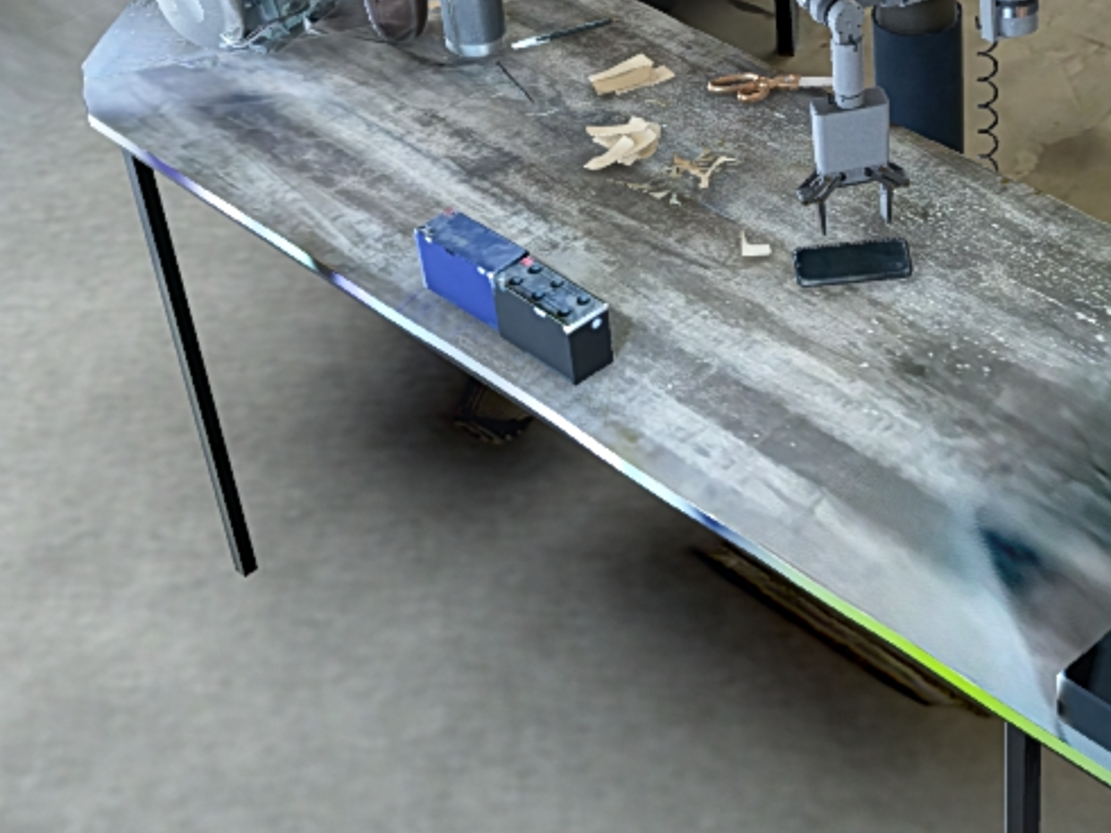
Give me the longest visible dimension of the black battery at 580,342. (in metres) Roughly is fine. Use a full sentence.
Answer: The maximum extent of the black battery at 580,342 is roughly 0.2 metres.
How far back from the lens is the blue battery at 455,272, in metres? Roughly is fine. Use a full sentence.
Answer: By my estimate, the blue battery at 455,272 is 3.2 metres from the camera.
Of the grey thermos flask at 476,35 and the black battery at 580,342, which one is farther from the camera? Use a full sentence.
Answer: Comparing the grey thermos flask at 476,35 and the black battery at 580,342, the more distant object is the grey thermos flask.
